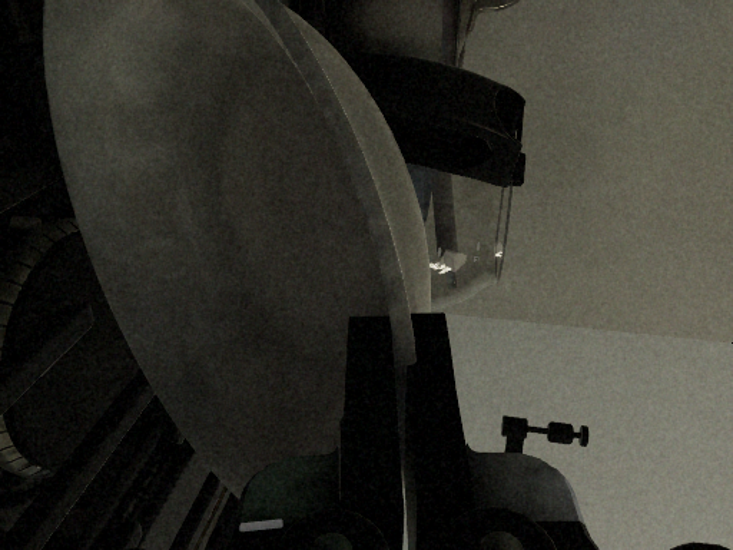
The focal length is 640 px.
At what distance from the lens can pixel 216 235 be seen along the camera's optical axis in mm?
188

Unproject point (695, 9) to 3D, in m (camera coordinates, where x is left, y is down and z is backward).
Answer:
(-0.376, -0.304, -0.733)

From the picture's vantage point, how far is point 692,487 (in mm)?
1048

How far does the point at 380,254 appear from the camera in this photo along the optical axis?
85 millimetres

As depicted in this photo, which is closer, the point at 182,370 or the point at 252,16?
the point at 252,16

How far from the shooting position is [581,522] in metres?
0.07

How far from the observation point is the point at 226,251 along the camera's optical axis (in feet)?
0.62

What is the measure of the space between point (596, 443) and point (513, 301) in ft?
0.97

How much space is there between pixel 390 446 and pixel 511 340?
0.93 metres

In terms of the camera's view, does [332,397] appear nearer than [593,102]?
Yes

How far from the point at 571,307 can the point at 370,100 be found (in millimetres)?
881

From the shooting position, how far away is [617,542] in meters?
1.13

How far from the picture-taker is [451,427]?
80 millimetres

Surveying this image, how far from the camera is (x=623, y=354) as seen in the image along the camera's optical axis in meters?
0.96

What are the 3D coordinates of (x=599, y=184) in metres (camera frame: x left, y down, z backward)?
(-0.307, -0.120, -0.845)

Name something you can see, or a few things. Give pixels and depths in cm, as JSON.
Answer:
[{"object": "black stove", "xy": [80, 476], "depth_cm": 21.0}]

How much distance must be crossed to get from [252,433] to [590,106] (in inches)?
29.45

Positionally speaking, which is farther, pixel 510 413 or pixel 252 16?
pixel 510 413
